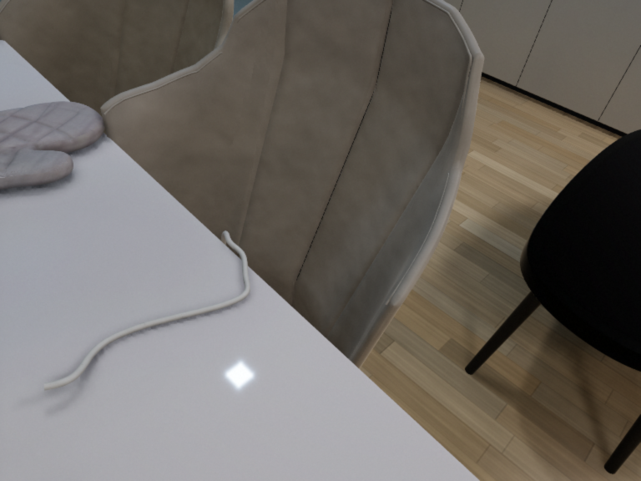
Guess how far the power cord at <85, 360> is from the lens. Answer in mm.
The depth of the power cord at <85, 360> is 434mm.
Guess how far the grey quilted oven mitt at <40, 139> is from the lens. Answer in mm.
The depth of the grey quilted oven mitt at <40, 139> is 644mm.
Guess how far the point at <26, 277> is from the lens. Answer in mm.
The depth of the point at <26, 277> is 511mm.
